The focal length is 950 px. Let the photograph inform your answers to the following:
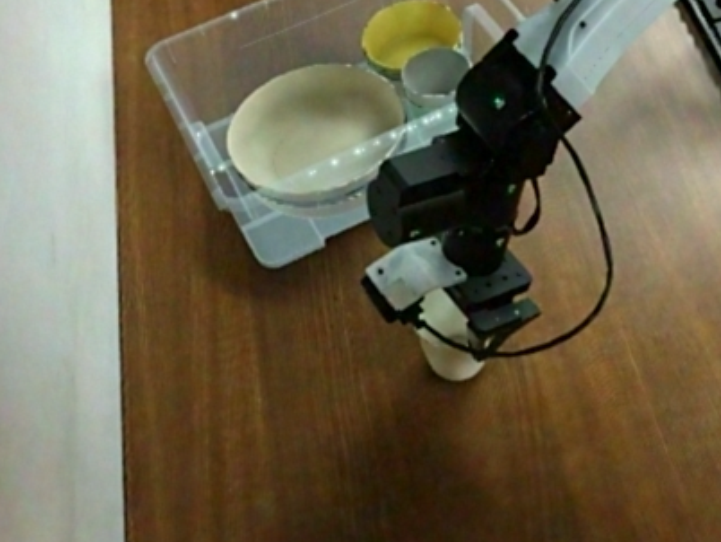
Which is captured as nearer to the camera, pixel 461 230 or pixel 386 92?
pixel 461 230

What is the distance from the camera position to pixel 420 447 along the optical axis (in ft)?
2.987

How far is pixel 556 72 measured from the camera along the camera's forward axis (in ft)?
2.226

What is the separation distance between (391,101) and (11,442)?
58.1 centimetres

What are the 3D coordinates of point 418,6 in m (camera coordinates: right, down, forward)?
(0.072, -0.321, 1.174)

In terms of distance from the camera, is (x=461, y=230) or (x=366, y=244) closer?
(x=461, y=230)

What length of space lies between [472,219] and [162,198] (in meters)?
0.498

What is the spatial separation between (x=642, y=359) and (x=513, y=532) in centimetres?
22.0

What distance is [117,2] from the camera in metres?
1.377

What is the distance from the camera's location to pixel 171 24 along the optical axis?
133.3 cm

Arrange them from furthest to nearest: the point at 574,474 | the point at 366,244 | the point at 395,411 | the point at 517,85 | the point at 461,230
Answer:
1. the point at 366,244
2. the point at 395,411
3. the point at 574,474
4. the point at 461,230
5. the point at 517,85

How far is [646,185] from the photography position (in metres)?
1.052

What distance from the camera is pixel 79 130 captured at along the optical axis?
1081mm

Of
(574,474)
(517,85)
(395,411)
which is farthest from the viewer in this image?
(395,411)

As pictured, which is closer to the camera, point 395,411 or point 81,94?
point 395,411

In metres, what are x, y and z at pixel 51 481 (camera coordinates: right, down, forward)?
(-0.246, 0.168, 0.767)

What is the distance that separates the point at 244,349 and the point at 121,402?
0.137m

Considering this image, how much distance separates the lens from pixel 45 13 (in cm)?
105.9

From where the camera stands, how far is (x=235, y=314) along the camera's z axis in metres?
1.035

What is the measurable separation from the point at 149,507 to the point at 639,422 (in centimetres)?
47.6

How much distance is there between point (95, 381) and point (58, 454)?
0.145 meters

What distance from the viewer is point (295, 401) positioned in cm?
96.2

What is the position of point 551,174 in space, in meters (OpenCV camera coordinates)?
(0.218, -0.109, 1.081)
